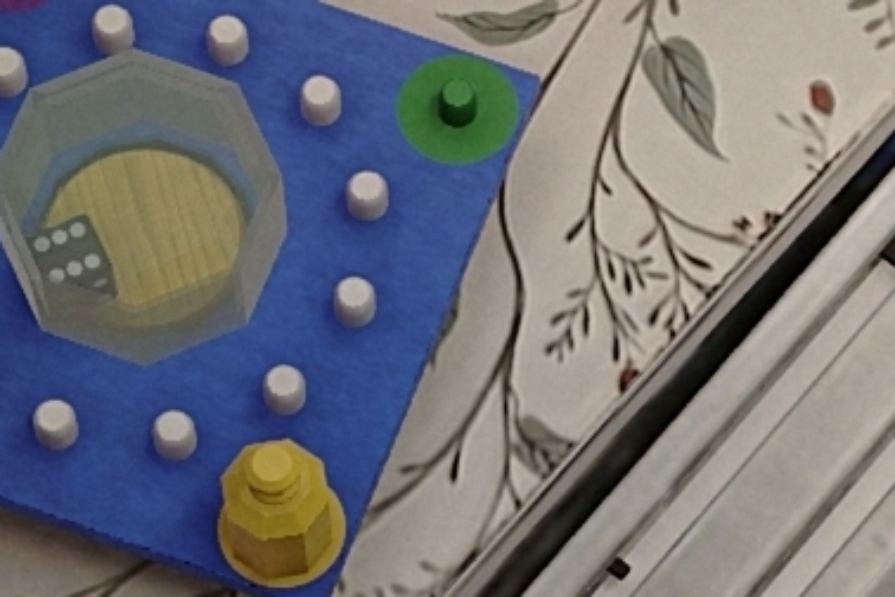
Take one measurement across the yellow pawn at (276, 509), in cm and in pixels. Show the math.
Physical span ≈ 2.2 cm
Opposite edges: (227, 517), (328, 501)
Span in the image = √((328 − 227)² + (517 − 501)²) = 102 px
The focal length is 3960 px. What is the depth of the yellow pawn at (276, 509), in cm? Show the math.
Distance from the camera = focal length × physical span ÷ span in the image = 3960 × 2.2 ÷ 102 = 85.4 cm
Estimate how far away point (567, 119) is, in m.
0.944
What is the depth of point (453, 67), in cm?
91.4
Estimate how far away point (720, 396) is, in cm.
92.0
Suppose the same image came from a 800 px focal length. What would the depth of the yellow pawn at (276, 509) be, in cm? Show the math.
Distance from the camera = focal length × physical span ÷ span in the image = 800 × 2.2 ÷ 102 = 17.3 cm
